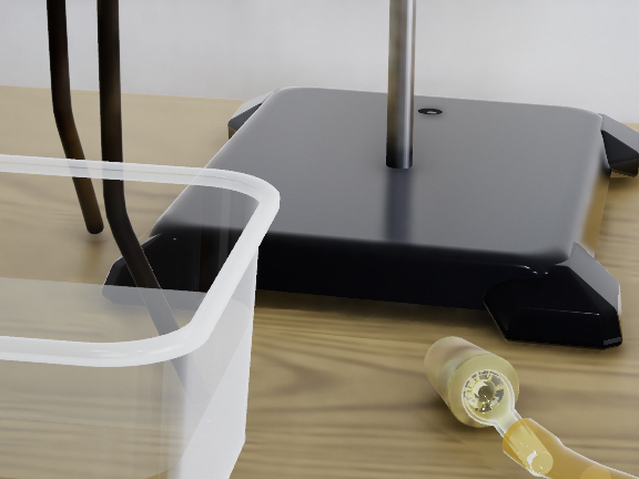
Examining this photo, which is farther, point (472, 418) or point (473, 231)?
point (473, 231)

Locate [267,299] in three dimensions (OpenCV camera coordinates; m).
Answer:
(-0.016, 0.018, 0.630)

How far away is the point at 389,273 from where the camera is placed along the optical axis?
0.610 m

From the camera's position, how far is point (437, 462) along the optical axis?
0.518 metres

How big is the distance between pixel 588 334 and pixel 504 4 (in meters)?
0.288

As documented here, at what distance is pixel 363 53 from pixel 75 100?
12.1 centimetres

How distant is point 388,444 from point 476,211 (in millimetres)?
137

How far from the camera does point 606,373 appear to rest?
0.580 m

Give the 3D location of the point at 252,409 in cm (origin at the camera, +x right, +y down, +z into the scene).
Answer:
(-1.8, 4.5, 54.8)

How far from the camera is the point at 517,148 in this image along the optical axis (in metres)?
0.720

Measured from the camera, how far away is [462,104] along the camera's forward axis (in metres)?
0.776

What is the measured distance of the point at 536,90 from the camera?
2.831 ft

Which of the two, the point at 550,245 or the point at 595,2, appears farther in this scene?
the point at 595,2

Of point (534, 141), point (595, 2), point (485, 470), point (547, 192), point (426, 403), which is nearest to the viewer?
point (485, 470)

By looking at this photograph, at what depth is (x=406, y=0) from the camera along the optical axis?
0.672 m

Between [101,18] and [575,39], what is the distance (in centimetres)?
35.1

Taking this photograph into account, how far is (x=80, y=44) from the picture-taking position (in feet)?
2.885
